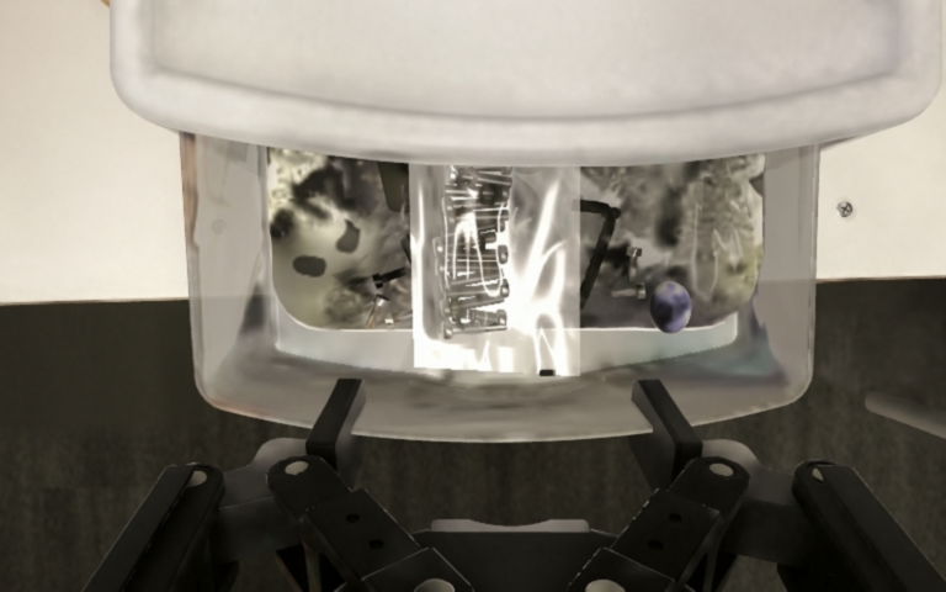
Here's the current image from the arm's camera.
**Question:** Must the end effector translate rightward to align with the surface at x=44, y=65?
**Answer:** no

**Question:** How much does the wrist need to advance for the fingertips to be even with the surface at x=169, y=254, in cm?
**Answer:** 13 cm

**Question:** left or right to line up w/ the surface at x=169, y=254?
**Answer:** left

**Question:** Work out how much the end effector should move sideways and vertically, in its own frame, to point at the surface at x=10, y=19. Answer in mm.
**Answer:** left 226 mm and up 111 mm

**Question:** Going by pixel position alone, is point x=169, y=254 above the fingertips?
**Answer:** yes

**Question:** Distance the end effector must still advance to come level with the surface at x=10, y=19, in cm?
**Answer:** 16 cm

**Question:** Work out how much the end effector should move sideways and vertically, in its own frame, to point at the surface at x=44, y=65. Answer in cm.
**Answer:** left 21 cm and up 9 cm

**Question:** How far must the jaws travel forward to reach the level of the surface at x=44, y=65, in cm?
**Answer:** 16 cm

